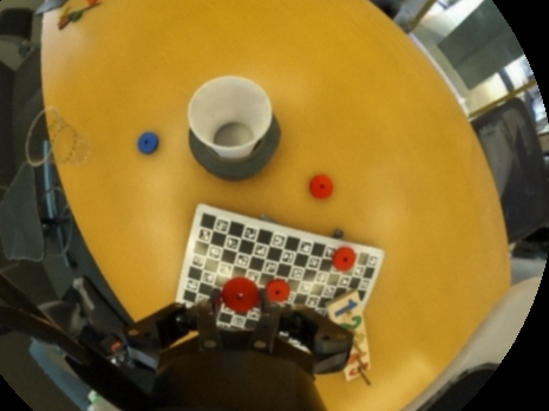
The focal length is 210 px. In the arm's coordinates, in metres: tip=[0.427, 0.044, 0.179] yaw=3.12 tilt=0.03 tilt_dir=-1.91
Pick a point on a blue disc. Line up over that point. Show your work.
Blue disc: pixel (149, 138)
Spot straight below the gripper: (241, 271)
Offset right in the image ≈ -0.147 m
Offset up in the image ≈ 0.197 m
Image right, in the arm's axes = (cos(yaw), sin(yaw)) = (cos(3.12), sin(3.12)) = (-1.000, 0.022)
Image up, in the arm's axes = (-sin(yaw), cos(yaw)) = (-0.022, -1.000)
Move = offset right × image right + offset up × image up = -0.147 × (-1.000, 0.022) + 0.197 × (-0.022, -1.000) = (0.143, -0.200) m
Target = tip + move = (0.427, 0.044) + (0.143, -0.200) = (0.570, -0.156) m
Length of the move = √(0.143² + (-0.200)²) = 0.246 m
Lined up to begin with (within 0.02 m)? 0.246 ≥ 0.02, so no
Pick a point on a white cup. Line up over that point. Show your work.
White cup: pixel (230, 129)
Spot straight below the gripper: (241, 271)
Offset right in the image ≈ -0.016 m
Offset up in the image ≈ 0.208 m
Image right, in the arm's axes = (cos(yaw), sin(yaw)) = (cos(3.12), sin(3.12)) = (-1.000, 0.022)
Image up, in the arm's axes = (-sin(yaw), cos(yaw)) = (-0.022, -1.000)
Move = offset right × image right + offset up × image up = -0.016 × (-1.000, 0.022) + 0.208 × (-0.022, -1.000) = (0.011, -0.208) m
Target = tip + move = (0.427, 0.044) + (0.011, -0.208) = (0.438, -0.164) m
Length of the move = √(0.011² + (-0.208)²) = 0.208 m
Lined up to begin with (within 0.02 m)? 0.208 ≥ 0.02, so no
